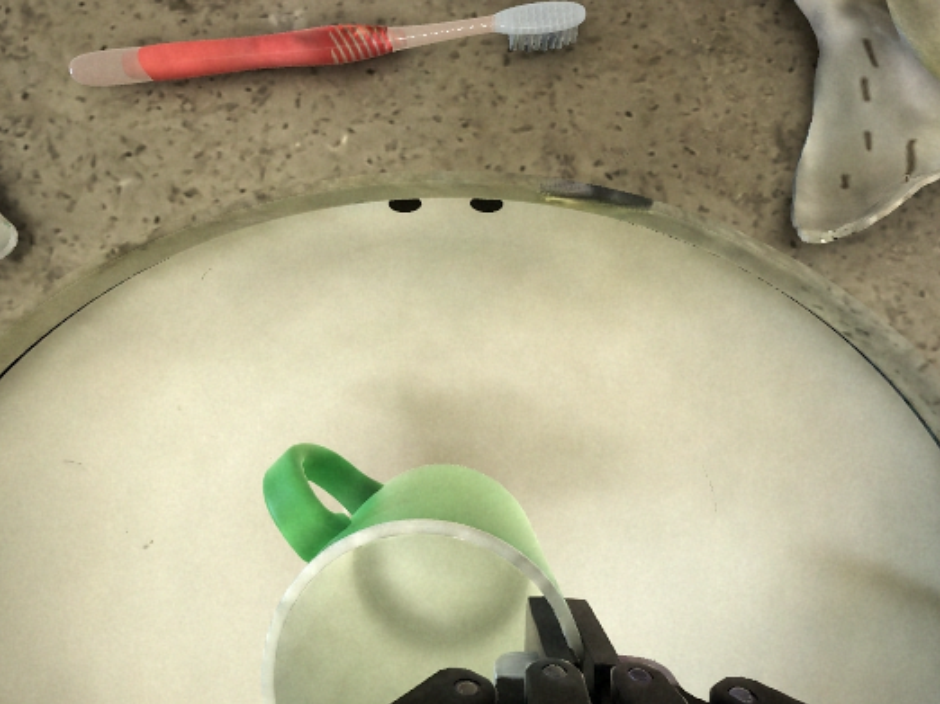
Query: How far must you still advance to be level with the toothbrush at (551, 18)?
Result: about 4.3 centimeters
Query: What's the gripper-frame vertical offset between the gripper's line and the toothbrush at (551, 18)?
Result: 19.9 centimeters up
